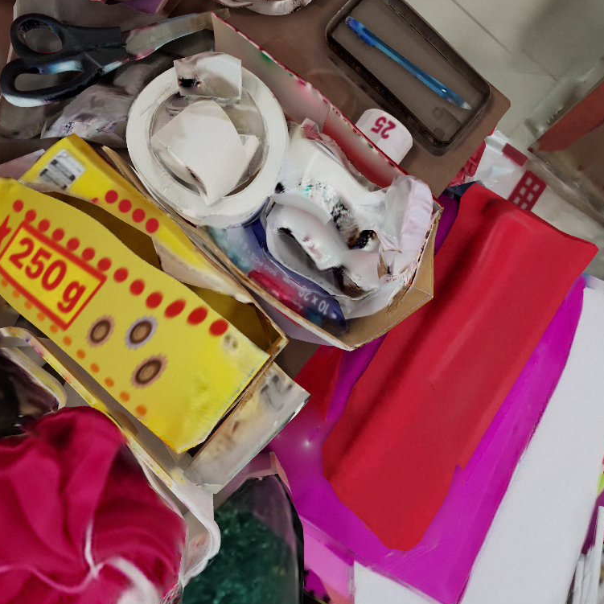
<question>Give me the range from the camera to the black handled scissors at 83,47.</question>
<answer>Roughly 0.308 m.</answer>
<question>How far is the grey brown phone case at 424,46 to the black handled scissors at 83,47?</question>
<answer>Roughly 0.280 m.</answer>
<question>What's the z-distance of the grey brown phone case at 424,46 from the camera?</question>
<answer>Roughly 0.382 m.</answer>
